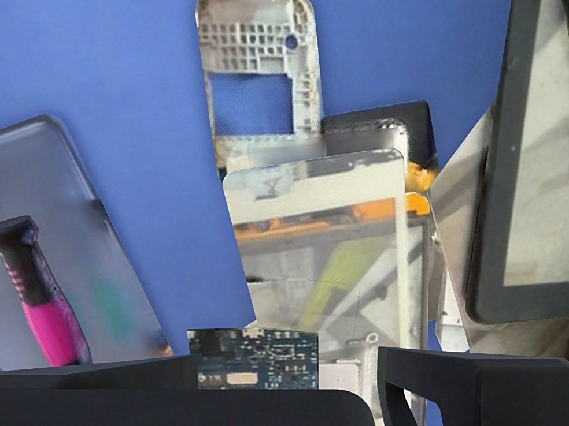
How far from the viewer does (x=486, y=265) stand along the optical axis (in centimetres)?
16.1

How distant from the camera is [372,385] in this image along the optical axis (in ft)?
0.577

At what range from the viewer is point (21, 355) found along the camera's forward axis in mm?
191

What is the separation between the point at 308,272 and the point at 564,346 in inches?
5.01

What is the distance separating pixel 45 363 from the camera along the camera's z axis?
7.59 inches

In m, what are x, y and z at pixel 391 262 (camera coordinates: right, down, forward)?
(0.040, 0.018, 0.153)

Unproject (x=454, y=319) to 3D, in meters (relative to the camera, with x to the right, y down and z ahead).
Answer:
(0.076, 0.048, 0.181)

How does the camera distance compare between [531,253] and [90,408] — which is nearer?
[90,408]

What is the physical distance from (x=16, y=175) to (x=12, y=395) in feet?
0.413

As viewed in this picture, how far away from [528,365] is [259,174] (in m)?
0.091

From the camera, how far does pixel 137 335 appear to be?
0.630 feet

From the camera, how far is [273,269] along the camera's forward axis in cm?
14.8

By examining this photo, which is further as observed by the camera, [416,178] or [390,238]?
[416,178]

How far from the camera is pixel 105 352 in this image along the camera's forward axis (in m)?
0.193

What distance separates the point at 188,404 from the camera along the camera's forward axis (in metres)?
0.064

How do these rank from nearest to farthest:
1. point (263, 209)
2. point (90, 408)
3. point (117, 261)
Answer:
point (90, 408) < point (263, 209) < point (117, 261)

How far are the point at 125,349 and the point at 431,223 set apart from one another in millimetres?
151

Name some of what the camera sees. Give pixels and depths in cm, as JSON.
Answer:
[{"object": "white phone housing", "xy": [244, 98], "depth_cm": 16.0}, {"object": "tablet touch screen", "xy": [534, 248], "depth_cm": 16.0}]
